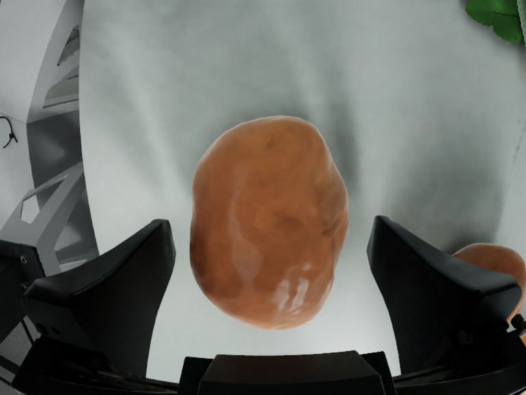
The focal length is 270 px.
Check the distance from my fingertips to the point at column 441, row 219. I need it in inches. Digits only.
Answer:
4.1
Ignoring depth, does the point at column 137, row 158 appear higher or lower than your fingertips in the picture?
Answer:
Higher.
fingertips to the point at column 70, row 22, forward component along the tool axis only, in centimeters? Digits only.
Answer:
9.0
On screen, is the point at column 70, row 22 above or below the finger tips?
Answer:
Above.
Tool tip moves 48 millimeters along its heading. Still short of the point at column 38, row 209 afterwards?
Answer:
Yes.
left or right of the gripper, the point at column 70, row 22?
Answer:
left
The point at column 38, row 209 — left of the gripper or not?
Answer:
Yes.
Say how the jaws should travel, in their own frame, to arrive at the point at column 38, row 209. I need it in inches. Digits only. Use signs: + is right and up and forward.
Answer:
(-10.9, -2.3, 4.4)
